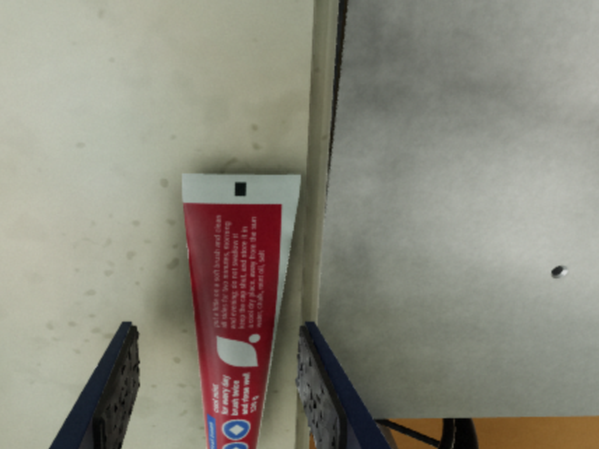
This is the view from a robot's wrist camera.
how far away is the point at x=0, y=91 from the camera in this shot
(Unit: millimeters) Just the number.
112

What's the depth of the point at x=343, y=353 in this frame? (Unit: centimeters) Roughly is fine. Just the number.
39

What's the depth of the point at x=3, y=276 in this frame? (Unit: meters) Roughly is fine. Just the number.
0.14

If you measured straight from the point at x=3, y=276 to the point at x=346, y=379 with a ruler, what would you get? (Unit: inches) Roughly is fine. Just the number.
5

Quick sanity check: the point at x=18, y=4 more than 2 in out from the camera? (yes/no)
Yes.

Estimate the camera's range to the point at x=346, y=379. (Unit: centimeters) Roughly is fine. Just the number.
13

